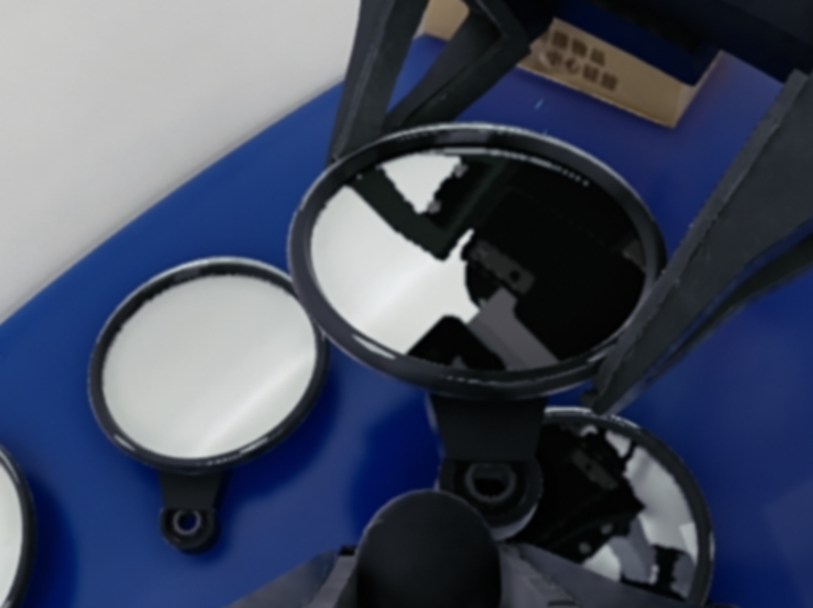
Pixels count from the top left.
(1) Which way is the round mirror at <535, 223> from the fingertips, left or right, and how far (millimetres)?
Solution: Right 24 millimetres.
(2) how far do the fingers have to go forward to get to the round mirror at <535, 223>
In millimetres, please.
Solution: 57 millimetres.
